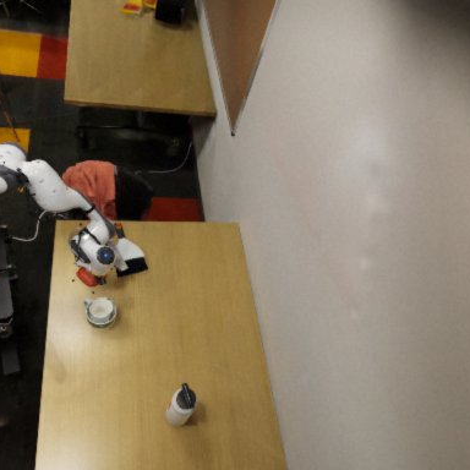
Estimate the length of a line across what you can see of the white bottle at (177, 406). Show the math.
Real size ≈ 8.7 cm
Edges: (169, 402), (191, 413)
Size in pixels = sqrt((191 - 169)^2 + (413 - 402)^2) = 25 px
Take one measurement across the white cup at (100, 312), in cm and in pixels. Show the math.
Real size ≈ 9.9 cm
Edges: (100, 298), (100, 322)
Size in pixels = 322 - 298 = 24 px
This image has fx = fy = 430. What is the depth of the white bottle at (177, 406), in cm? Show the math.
Distance = focal length * real size / size in pixels = 430 * 8.7 / 25 = 149.6 cm
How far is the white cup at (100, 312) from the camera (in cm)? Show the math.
Distance = focal length * real size / size in pixels = 430 * 9.9 / 24 = 177.4 cm
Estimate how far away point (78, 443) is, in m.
1.555
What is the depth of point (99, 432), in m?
1.590
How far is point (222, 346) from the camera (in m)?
1.890
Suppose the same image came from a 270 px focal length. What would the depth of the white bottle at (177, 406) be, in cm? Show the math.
Distance = focal length * real size / size in pixels = 270 * 8.7 / 25 = 94.0 cm
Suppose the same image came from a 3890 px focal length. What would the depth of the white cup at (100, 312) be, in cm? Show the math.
Distance = focal length * real size / size in pixels = 3890 * 9.9 / 24 = 1604.6 cm
